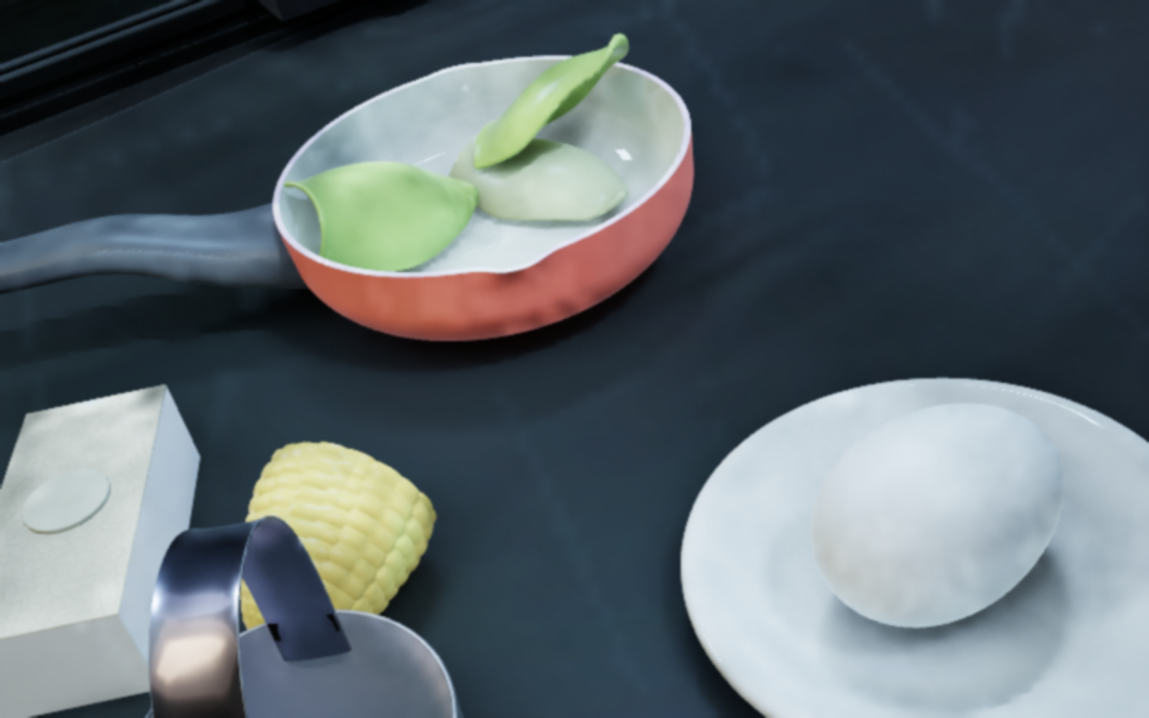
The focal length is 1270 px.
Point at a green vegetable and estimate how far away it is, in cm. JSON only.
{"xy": [394, 198], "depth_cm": 35.1}
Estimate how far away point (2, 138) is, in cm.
49.3
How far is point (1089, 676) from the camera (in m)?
0.22
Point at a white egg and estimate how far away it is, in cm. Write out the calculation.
Location: (989, 516)
Endpoints: (820, 572), (1057, 454)
Size in the image = √((1057 - 820)² + (572 - 454)²) = 265 px
Actual size ≈ 4.8 cm
Distance from the camera = focal length × actual size / size in the image = 1270 × 4.8 / 265 = 23.0 cm
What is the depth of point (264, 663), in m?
0.23
